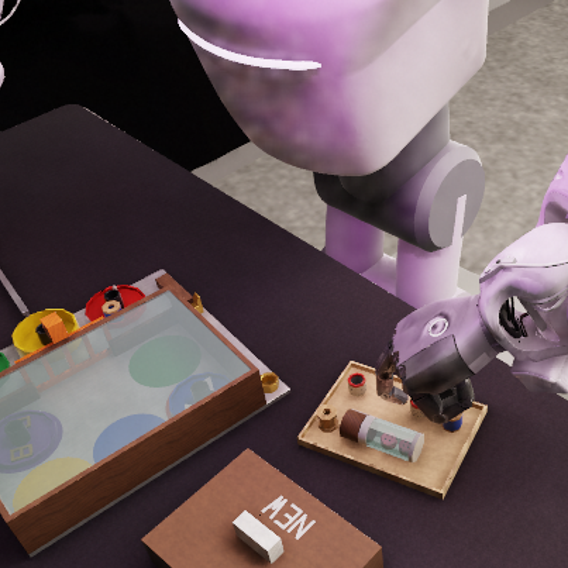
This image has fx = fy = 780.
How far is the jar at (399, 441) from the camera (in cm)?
80.4
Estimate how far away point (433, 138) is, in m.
1.098
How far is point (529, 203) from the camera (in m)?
2.350
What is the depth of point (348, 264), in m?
1.340
